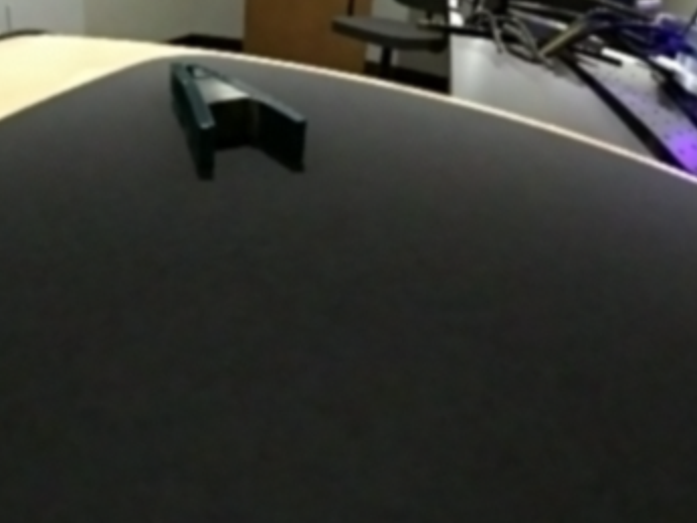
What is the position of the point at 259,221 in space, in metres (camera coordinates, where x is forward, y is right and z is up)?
(0.082, -0.016, 0.007)

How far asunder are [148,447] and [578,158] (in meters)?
0.14

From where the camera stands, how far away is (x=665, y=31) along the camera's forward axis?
12.51 inches

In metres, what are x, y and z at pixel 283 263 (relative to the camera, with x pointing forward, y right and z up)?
(0.074, -0.010, 0.000)

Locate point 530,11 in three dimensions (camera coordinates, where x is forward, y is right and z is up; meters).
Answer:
(0.744, 0.351, 0.447)

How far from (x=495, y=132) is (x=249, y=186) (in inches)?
3.35

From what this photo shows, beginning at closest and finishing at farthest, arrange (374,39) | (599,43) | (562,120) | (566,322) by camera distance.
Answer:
(566,322) < (562,120) < (599,43) < (374,39)

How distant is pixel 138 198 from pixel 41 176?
2.6 centimetres

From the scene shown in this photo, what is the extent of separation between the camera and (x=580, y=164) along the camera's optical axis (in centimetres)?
13.0

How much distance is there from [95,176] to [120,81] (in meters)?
0.07

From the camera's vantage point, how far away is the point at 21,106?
0.12m

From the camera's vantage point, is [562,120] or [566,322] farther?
[562,120]

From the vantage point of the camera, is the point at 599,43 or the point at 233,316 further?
the point at 599,43

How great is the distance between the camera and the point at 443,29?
463mm

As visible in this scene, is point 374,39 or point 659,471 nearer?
point 659,471

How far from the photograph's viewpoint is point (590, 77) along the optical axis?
39.5 cm

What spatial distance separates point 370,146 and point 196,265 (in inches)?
2.40

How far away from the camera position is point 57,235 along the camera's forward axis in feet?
0.23

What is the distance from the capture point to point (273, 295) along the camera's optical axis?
6.8 cm

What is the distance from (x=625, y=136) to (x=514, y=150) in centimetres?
22.7

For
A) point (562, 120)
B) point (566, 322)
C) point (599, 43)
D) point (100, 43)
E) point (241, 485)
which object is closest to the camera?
point (241, 485)

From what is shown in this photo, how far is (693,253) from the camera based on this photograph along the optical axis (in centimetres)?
9.8

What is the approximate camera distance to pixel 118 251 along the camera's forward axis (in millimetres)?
69
